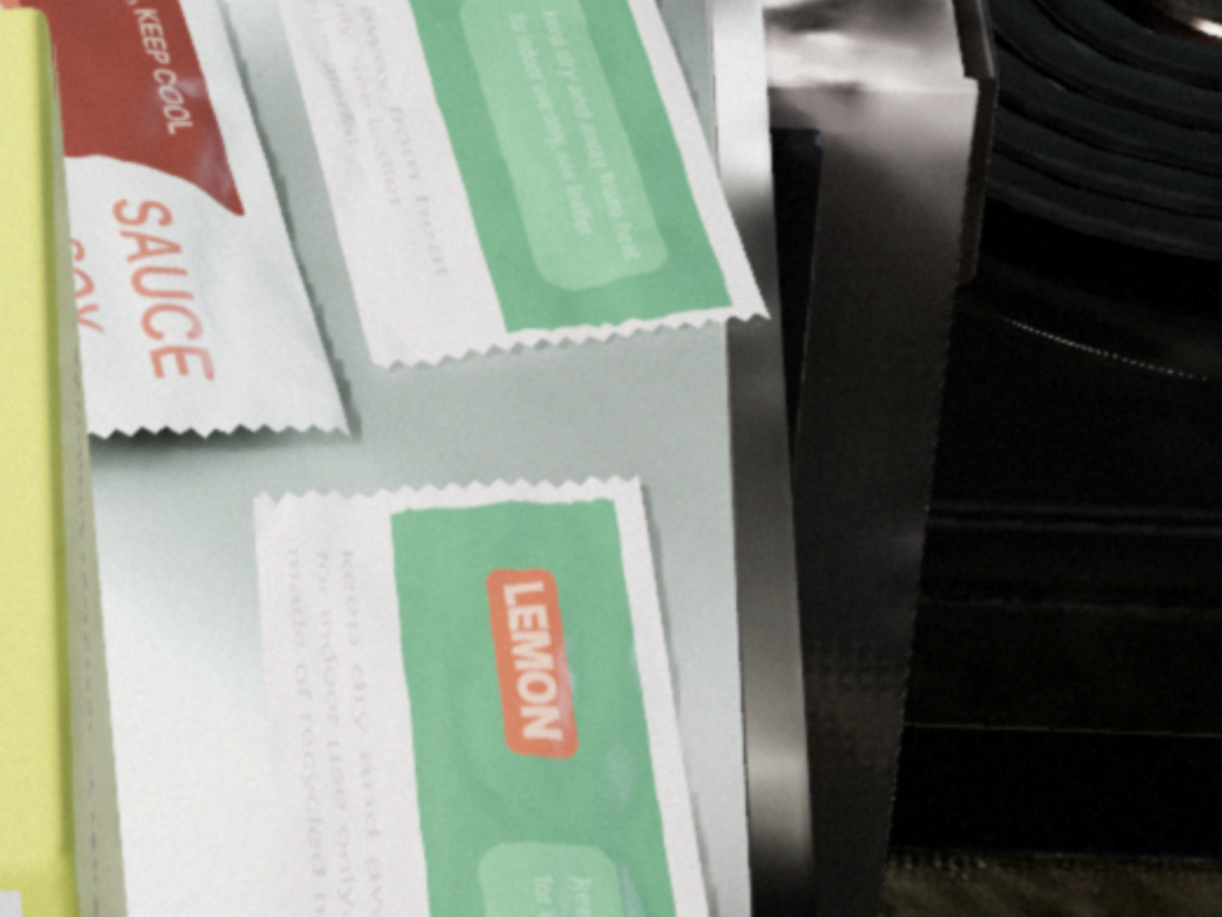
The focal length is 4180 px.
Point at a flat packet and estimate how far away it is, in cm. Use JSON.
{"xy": [423, 657], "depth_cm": 35.5}
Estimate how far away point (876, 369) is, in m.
0.441
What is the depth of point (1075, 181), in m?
0.734
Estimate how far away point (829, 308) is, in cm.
43.5
